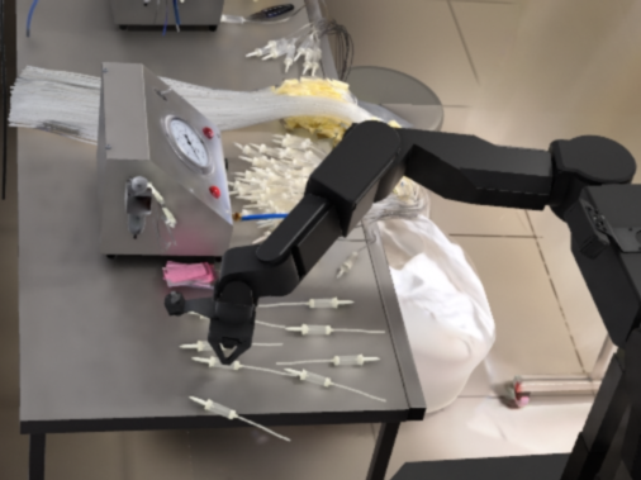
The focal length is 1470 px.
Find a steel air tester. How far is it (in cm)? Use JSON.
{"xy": [142, 142], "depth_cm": 236.1}
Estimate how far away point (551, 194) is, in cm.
234.2
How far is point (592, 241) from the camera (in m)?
2.121
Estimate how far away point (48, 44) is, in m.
2.895
